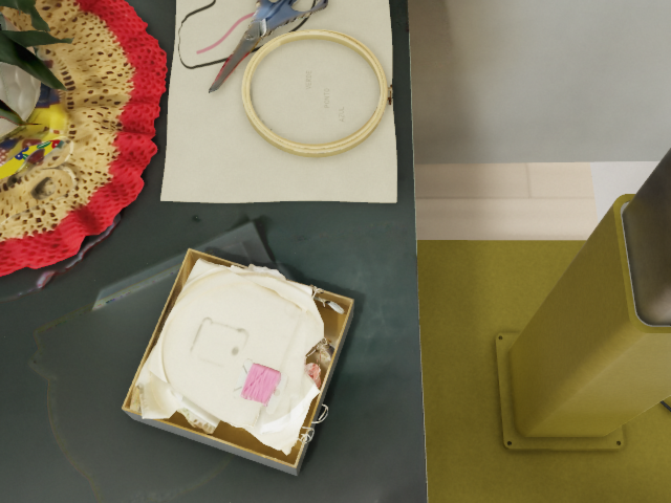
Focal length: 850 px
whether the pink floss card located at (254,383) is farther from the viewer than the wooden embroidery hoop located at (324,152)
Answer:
No.
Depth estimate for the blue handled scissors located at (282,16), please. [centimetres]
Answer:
94.0 cm.
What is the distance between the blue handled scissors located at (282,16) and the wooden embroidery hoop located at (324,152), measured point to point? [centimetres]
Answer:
17.7 cm.
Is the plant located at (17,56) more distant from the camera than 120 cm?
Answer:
No.
